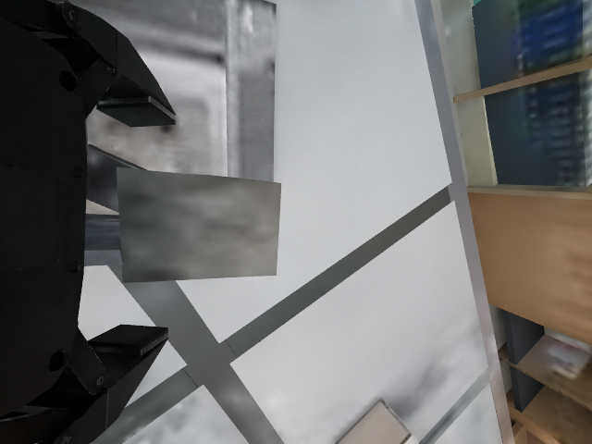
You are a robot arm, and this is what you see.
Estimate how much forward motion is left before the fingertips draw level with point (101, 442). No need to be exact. 17 cm
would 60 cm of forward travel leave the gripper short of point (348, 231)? no
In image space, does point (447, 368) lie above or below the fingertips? below
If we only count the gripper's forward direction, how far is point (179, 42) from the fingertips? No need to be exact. 13 cm
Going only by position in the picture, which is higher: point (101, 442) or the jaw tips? the jaw tips
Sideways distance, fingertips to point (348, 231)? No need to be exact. right by 14 cm
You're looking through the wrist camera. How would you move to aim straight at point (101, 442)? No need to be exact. left by 20 cm, then down by 29 cm
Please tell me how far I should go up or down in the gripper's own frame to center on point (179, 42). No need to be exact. up by 22 cm
